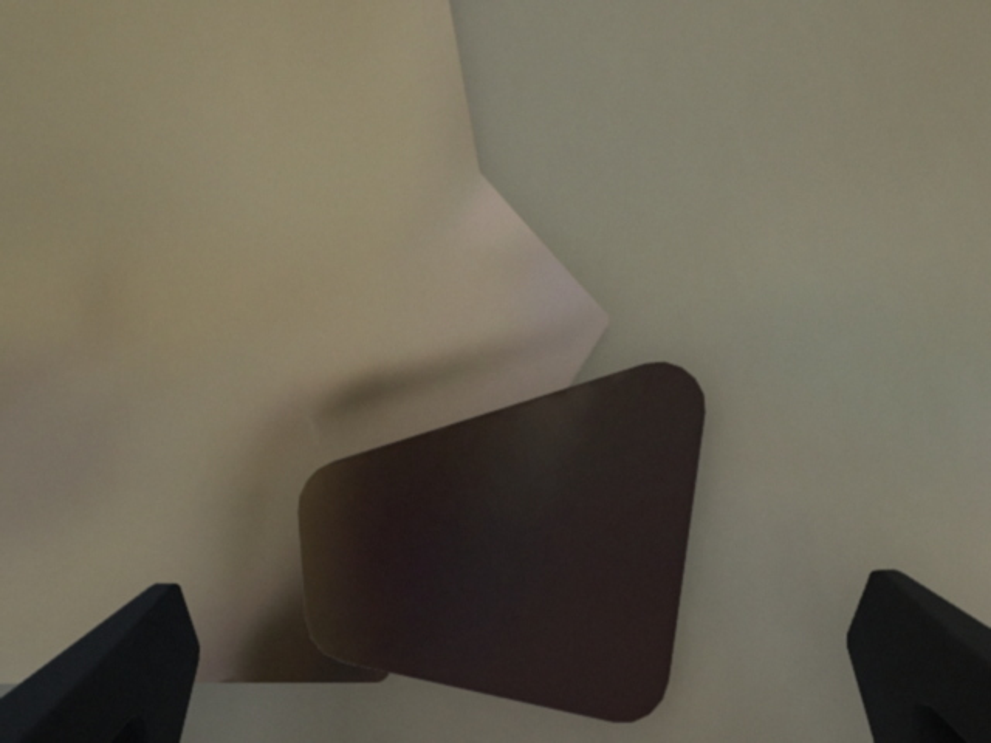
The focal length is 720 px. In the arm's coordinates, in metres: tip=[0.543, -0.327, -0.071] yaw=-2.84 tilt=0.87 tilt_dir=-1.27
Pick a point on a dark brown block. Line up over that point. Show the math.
Dark brown block: at (553, 581)
Spot straight below the gripper: (515, 610)
Error right in the picture ~ 0.006 m
Error up in the picture ~ 0.005 m
Picture right, in the arm's axes = (cos(yaw), sin(yaw)) = (cos(-2.84), sin(-2.84)) = (-0.955, -0.297)
Picture up, in the arm's axes = (-sin(yaw), cos(yaw)) = (0.297, -0.955)
Move = error right * picture right + error up * picture up = 0.006 * (-0.955, -0.297) + 0.005 * (0.297, -0.955) = (-0.004, -0.007) m
Goal = tip + move = (0.543, -0.327) + (-0.004, -0.007) = (0.539, -0.334) m
Distance to move = sqrt((-0.004)**2 + (-0.007)**2) = 0.008 m
Lined up to begin with (within 0.02 m)? 0.008 < 0.02, so yes
